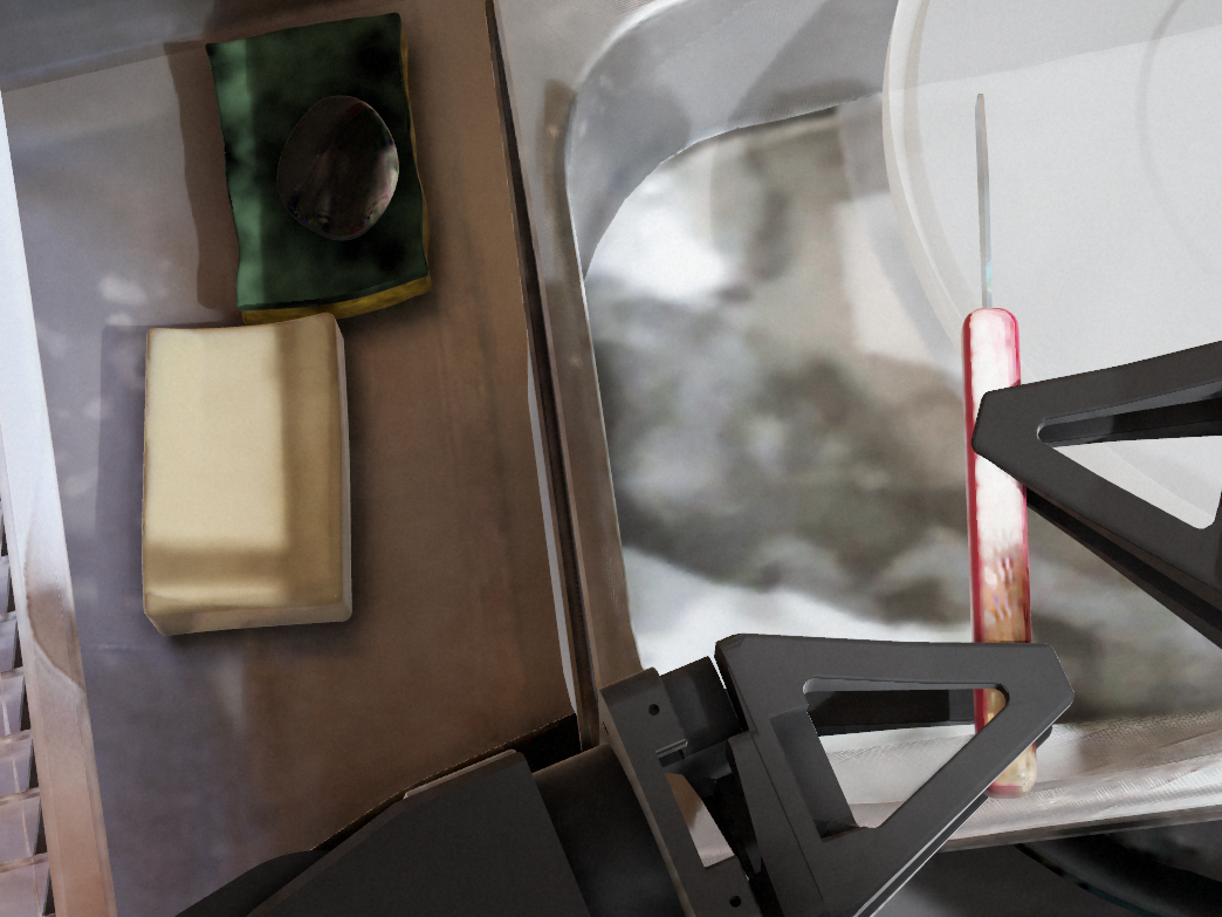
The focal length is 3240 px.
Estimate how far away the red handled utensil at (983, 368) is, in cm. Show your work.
True span ≈ 1.4 cm
Endpoints: (962, 370), (1020, 367)
Apparent span = √((1020 − 962)² + (370 − 367)²) = 58 px
Distance = focal length × true span / apparent span = 3240 × 1.4 / 58 = 78.2 cm
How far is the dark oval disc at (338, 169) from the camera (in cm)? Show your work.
True span ≈ 4.6 cm
Endpoints: (309, 229), (370, 106)
Apparent span = √((370 − 309)² + (229 − 106)²) = 137 px
Distance = focal length × true span / apparent span = 3240 × 4.6 / 137 = 108.8 cm
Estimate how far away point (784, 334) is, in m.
0.98
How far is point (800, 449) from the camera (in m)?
0.97
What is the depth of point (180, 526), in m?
1.01
